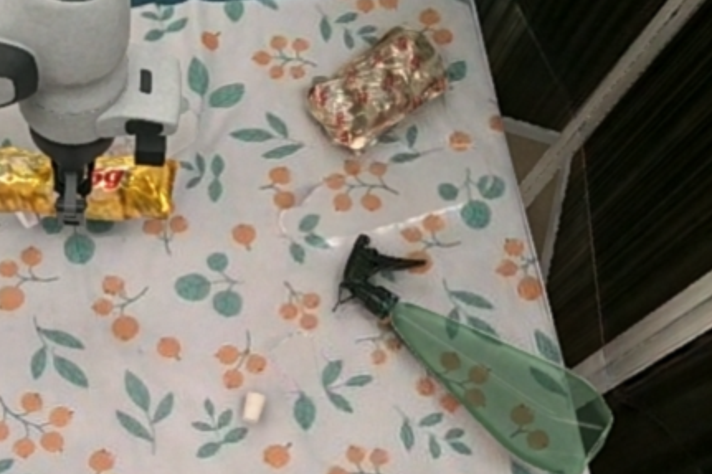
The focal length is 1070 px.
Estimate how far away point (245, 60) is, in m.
1.20
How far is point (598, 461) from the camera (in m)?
1.48
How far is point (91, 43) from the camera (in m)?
0.73
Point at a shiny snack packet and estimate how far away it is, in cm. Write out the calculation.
Position in the image: (400, 63)
Edges: (357, 57), (402, 118)
Span in the image = √((402 - 357)² + (118 - 57)²) = 76 px
Real span ≈ 8.6 cm
Depth = focal length · real span / span in the image = 1070 · 8.6 / 76 = 121.1 cm
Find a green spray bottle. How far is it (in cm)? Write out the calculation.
Position in the image: (577, 417)
Edges: (411, 348), (602, 443)
Span in the image = √((602 - 411)² + (443 - 348)²) = 213 px
Real span ≈ 20.3 cm
Depth = focal length · real span / span in the image = 1070 · 20.3 / 213 = 102.0 cm
